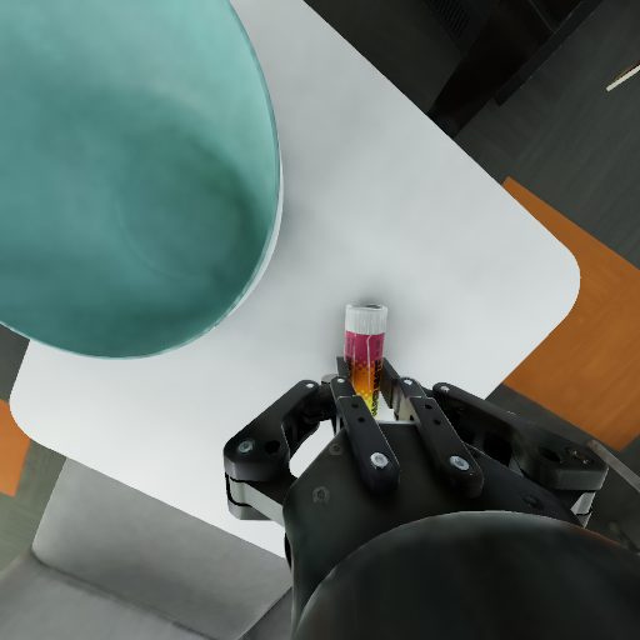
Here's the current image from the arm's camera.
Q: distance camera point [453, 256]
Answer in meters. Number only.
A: 0.151
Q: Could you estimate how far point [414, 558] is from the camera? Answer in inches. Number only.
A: 1.2
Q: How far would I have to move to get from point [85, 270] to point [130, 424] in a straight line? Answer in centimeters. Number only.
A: 14.5
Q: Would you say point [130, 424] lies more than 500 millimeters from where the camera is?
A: no
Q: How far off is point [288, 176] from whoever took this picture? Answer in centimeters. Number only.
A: 14.1
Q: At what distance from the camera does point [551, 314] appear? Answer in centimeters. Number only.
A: 15.9
